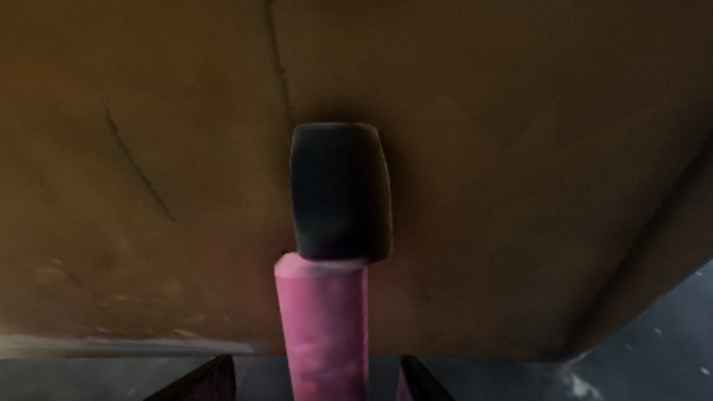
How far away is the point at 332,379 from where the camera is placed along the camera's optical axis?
7.2 cm

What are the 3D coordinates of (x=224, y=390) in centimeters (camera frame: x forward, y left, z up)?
(7.2, 3.2, -4.6)

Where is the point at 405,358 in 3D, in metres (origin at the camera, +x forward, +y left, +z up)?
(0.076, -0.013, -0.040)

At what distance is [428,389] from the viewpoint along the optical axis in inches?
2.40

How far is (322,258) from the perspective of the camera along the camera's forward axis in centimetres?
6.0

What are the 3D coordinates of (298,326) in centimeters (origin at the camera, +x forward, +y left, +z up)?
(6.5, 1.3, -2.7)

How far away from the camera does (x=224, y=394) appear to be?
0.236ft

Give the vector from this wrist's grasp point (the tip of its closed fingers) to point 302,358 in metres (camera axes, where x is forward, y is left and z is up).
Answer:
(-0.010, 0.001, 0.010)

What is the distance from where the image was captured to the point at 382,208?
0.189ft

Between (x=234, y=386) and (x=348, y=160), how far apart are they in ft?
0.234

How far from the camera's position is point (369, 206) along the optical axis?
56mm

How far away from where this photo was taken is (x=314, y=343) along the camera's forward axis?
2.64 inches

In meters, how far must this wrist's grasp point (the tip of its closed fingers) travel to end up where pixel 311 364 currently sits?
0.013

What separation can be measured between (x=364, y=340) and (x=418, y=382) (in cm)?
1.4

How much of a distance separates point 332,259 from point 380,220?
0.013 meters

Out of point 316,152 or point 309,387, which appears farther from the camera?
point 309,387

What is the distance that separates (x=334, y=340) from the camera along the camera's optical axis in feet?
0.219

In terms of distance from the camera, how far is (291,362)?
0.071 m

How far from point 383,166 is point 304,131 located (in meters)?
0.016

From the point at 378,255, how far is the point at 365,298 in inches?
0.47

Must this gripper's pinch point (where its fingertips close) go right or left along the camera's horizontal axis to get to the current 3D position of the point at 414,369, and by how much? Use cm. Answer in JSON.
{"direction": "right", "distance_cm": 2.5}
